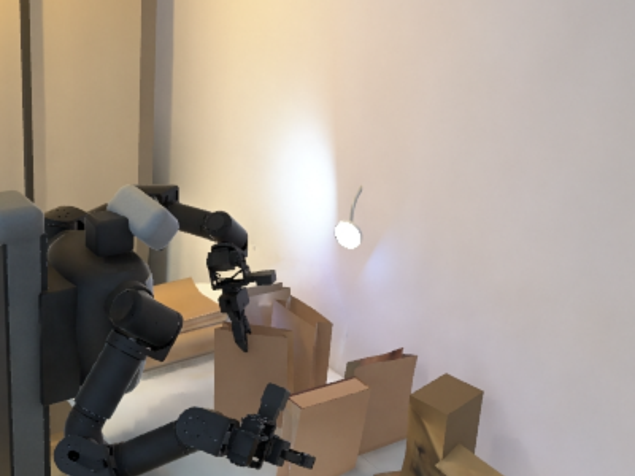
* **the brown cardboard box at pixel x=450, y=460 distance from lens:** 2.17 m
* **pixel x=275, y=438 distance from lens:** 1.86 m
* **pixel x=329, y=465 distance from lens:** 2.32 m
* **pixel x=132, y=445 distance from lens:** 1.80 m
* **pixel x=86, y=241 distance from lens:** 2.04 m
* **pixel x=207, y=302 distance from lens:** 3.23 m
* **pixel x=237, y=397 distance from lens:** 2.46 m
